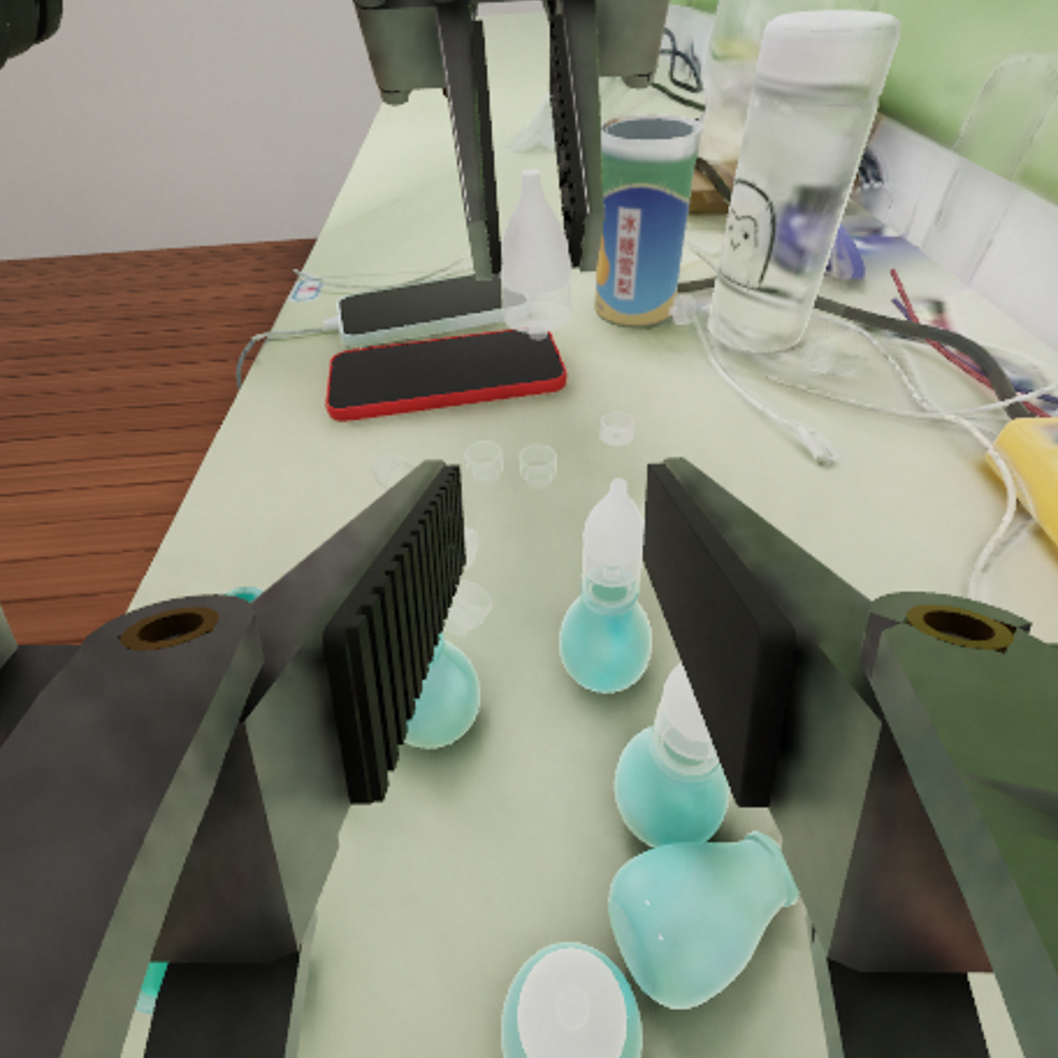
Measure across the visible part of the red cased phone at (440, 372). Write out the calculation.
Real size ~ 15.6 cm
Edge pixels: (327, 388), (561, 356)
Size in pixels = sqrt((561 - 327)**2 + (388 - 356)**2) = 236 px
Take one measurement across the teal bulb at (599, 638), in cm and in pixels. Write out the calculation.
Real size ~ 3.5 cm
Edge pixels: (559, 635), (651, 642)
Size in pixels = sqrt((651 - 559)**2 + (642 - 635)**2) = 92 px
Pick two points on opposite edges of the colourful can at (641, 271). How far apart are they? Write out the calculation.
Real size ~ 9.6 cm
Edge pixels: (637, 326), (648, 178)
Size in pixels = sqrt((648 - 637)**2 + (326 - 178)**2) = 148 px
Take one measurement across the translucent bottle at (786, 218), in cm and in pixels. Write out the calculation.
Real size ~ 6.5 cm
Edge pixels: (728, 207), (837, 229)
Size in pixels = sqrt((837 - 728)**2 + (229 - 207)**2) = 111 px
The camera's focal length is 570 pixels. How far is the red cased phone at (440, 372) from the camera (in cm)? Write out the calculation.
Distance from the camera = focal length * real size / size in pixels = 570 * 15.6 / 236 = 37.7 cm
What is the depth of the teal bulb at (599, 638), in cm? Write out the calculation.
Distance from the camera = focal length * real size / size in pixels = 570 * 3.5 / 92 = 21.7 cm
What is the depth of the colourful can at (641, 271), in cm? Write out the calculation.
Distance from the camera = focal length * real size / size in pixels = 570 * 9.6 / 148 = 37.0 cm
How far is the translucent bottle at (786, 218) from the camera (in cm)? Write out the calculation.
Distance from the camera = focal length * real size / size in pixels = 570 * 6.5 / 111 = 33.4 cm
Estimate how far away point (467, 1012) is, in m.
0.166
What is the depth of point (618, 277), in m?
0.406
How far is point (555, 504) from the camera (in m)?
0.306
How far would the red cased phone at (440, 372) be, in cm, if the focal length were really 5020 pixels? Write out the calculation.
Distance from the camera = focal length * real size / size in pixels = 5020 * 15.6 / 236 = 331.8 cm
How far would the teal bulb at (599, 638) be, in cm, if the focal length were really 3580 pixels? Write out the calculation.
Distance from the camera = focal length * real size / size in pixels = 3580 * 3.5 / 92 = 136.2 cm
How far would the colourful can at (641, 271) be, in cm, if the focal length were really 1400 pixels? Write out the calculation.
Distance from the camera = focal length * real size / size in pixels = 1400 * 9.6 / 148 = 90.8 cm
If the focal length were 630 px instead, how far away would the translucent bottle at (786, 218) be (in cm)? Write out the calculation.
Distance from the camera = focal length * real size / size in pixels = 630 * 6.5 / 111 = 36.9 cm
